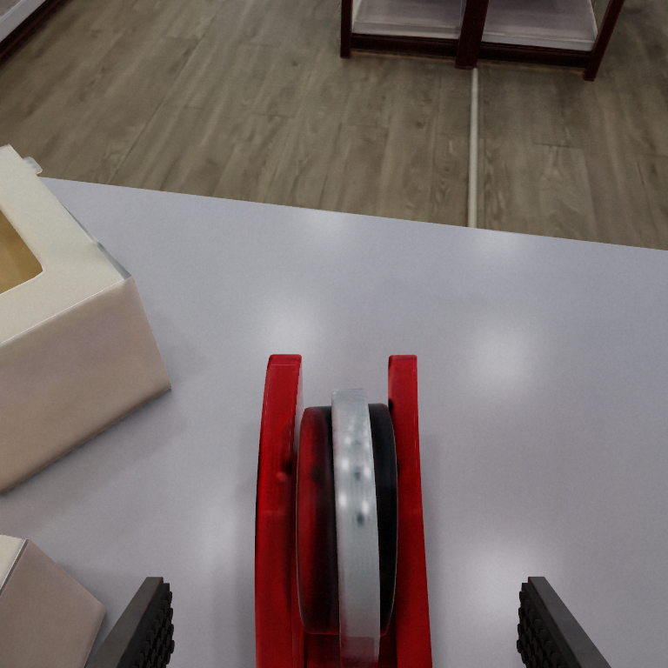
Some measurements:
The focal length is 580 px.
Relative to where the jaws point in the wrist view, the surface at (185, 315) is 5.6 centimeters up.
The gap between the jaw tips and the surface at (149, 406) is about 18.0 centimeters.
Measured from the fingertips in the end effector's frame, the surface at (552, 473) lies 10.8 centimeters to the right, 1.6 centimeters down and 12.0 centimeters forward.
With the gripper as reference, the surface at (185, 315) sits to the left.
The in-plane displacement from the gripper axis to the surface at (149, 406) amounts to 10.4 centimeters to the left and 1.1 centimeters up.
